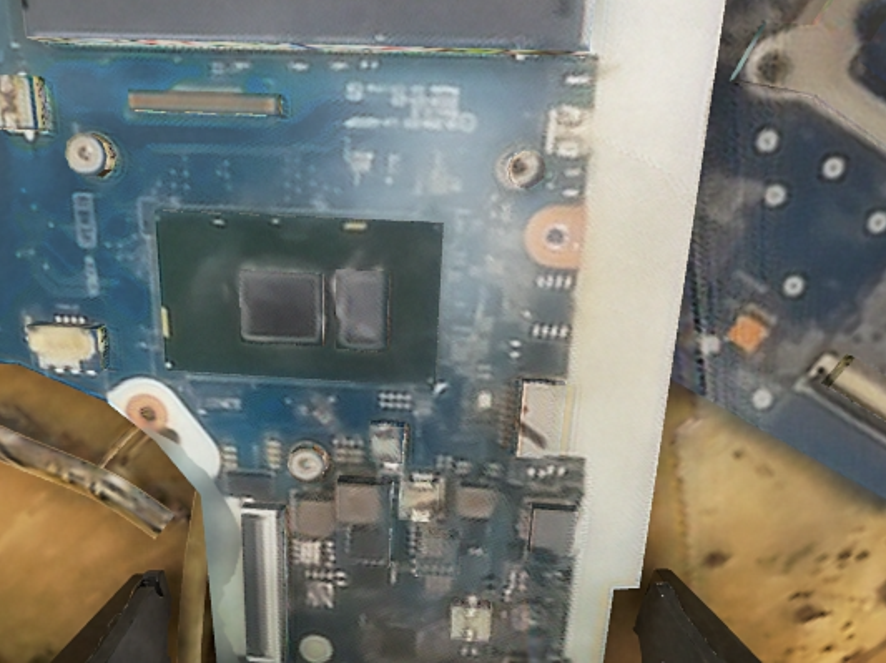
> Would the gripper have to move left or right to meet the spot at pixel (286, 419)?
left
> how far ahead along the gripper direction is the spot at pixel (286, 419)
approximately 1.0 centimetres
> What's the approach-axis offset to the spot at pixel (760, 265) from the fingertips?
approximately 1.6 centimetres
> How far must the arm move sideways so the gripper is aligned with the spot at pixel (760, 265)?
5.2 centimetres to the right
